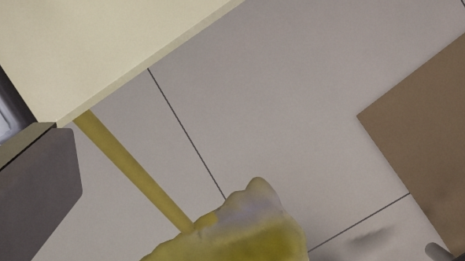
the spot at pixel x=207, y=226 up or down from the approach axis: down
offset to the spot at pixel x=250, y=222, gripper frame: 27 mm to the left; 143 mm down; 269 mm forward
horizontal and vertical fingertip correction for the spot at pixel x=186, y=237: 69 mm to the left; 154 mm down
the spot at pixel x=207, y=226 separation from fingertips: 311 mm
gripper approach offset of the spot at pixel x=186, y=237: 269 mm
